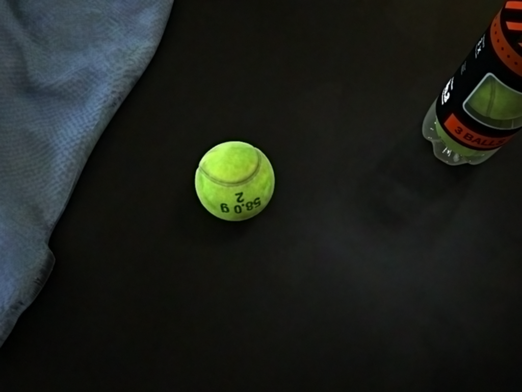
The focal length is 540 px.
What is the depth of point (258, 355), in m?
0.43
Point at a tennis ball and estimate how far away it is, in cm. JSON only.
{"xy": [238, 193], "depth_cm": 42.0}
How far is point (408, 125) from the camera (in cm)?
53.3
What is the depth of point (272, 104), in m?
0.53
